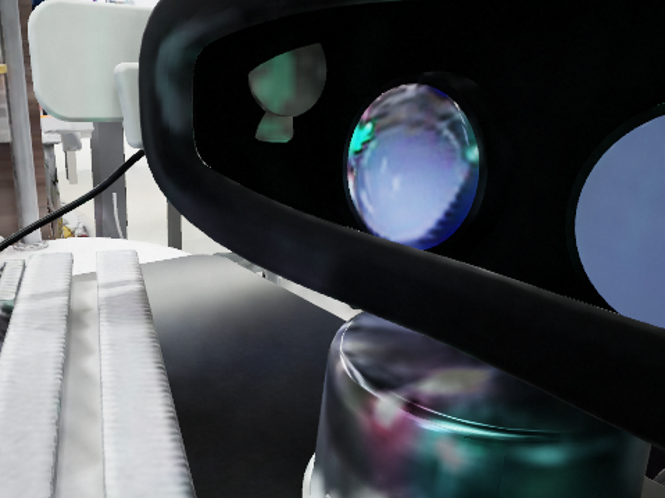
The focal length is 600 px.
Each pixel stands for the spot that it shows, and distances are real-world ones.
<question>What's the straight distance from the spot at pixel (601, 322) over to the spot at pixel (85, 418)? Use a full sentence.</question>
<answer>As the crow flies, the spot at pixel (601, 322) to the spot at pixel (85, 418) is 11.7cm.</answer>
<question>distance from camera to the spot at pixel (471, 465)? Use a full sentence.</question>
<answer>The distance from the camera to the spot at pixel (471, 465) is 13.0cm.</answer>
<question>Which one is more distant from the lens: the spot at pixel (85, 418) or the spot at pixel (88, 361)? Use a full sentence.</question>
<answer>Looking at the spot at pixel (85, 418) and the spot at pixel (88, 361), the one further back is the spot at pixel (88, 361).</answer>
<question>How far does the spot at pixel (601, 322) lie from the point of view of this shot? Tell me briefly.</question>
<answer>The spot at pixel (601, 322) sits 10.8cm from the camera.</answer>
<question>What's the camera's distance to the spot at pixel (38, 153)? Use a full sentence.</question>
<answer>From the lens, the spot at pixel (38, 153) is about 80.6cm away.</answer>
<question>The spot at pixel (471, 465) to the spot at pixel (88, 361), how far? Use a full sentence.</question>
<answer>The estimated distance from the spot at pixel (88, 361) to the spot at pixel (471, 465) is 11.0cm.</answer>
